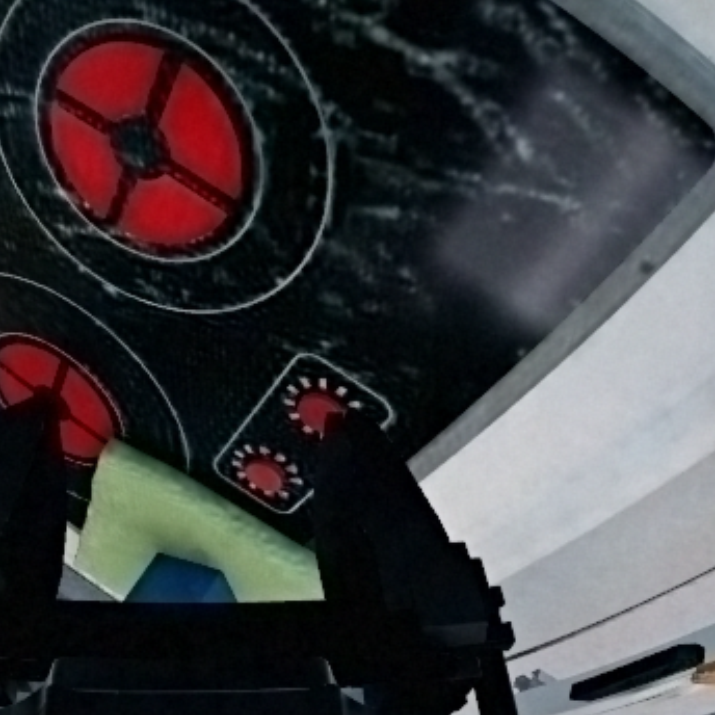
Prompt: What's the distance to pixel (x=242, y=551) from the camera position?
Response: ~22.0 cm

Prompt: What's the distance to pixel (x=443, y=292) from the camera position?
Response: ~14.8 cm

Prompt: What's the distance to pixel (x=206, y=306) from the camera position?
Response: ~17.3 cm

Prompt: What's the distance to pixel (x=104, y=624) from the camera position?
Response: ~9.5 cm

